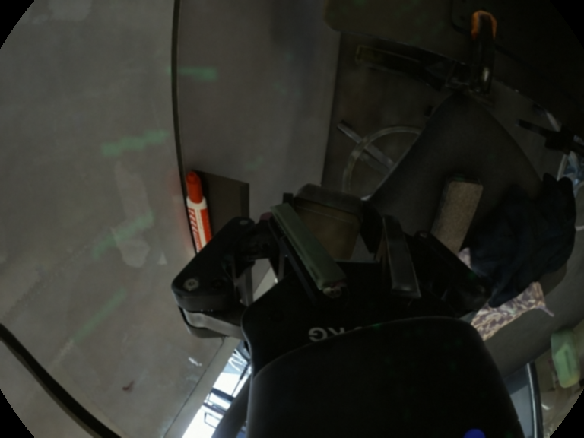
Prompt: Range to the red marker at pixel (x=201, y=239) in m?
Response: around 0.273 m

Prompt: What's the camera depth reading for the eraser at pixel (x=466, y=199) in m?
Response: around 0.250 m

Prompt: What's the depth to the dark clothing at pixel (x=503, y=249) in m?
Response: around 0.238 m

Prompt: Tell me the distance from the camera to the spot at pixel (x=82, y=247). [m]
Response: around 0.130 m

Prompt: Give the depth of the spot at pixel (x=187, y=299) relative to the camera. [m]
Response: around 0.071 m

